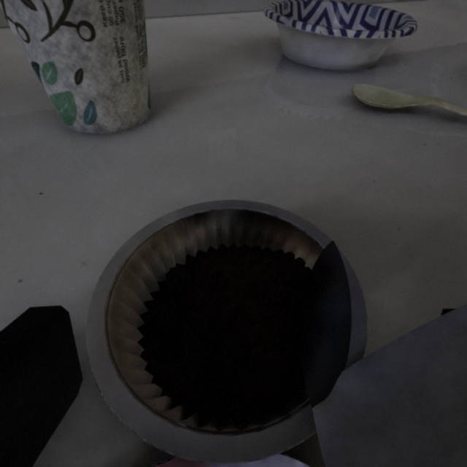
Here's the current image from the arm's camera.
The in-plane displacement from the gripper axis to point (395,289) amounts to 5.8 centimeters to the right and 1.1 centimeters down.
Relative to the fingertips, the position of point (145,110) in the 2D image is higher.
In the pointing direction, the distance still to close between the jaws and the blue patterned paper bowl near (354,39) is 23.0 centimeters.
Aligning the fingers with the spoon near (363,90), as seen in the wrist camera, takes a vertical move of 8.2 centimeters up.
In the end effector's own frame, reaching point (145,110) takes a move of 6.3 centimeters to the left, 6.2 centimeters up and 14.5 centimeters forward.
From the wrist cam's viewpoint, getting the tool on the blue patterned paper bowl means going up.
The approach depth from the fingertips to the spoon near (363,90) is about 19.4 centimeters.
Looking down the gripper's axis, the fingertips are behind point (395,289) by 3.5 centimeters.
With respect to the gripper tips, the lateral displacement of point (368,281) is 4.8 centimeters to the right.
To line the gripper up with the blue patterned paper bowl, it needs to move 10.3 centimeters to the right.
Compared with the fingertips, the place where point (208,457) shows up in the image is lower.
